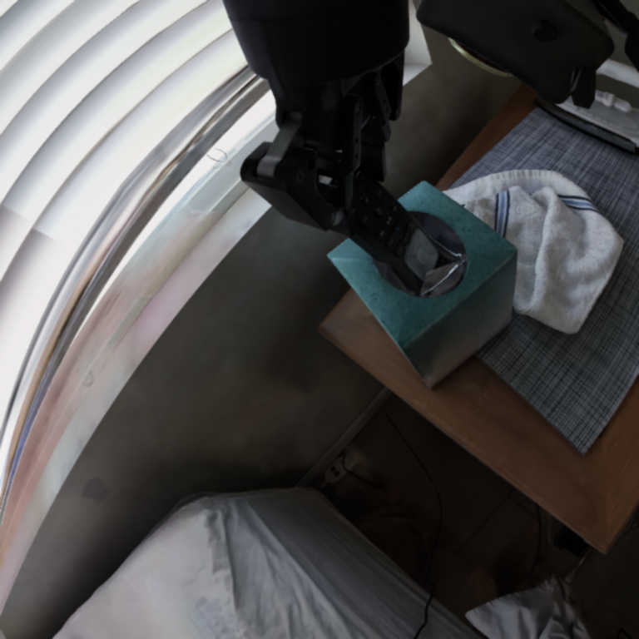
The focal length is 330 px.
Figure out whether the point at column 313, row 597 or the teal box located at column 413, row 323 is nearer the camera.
The teal box located at column 413, row 323.

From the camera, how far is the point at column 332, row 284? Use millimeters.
522 mm.

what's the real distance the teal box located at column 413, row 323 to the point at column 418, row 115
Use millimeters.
409 mm.

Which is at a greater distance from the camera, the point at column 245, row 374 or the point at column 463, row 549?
The point at column 463, row 549.

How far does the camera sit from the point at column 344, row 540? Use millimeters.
451 mm.

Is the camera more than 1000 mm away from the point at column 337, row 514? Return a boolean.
False

